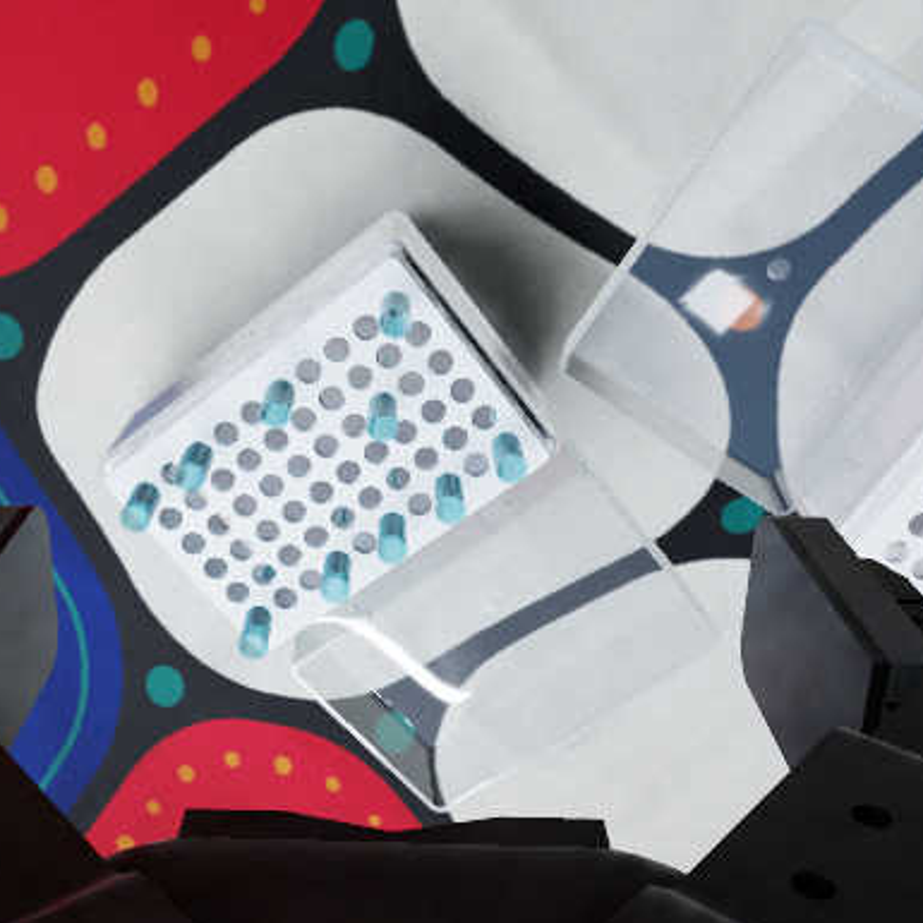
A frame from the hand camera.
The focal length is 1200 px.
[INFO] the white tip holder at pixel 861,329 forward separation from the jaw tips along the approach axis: 24.0 centimetres
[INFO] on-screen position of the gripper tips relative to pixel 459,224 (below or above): Below
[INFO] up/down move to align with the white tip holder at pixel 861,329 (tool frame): 2.9 centimetres down
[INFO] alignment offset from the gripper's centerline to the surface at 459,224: 1.9 centimetres right / 0.1 centimetres up
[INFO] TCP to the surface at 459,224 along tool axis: 25.4 centimetres
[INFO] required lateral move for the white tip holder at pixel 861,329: Right
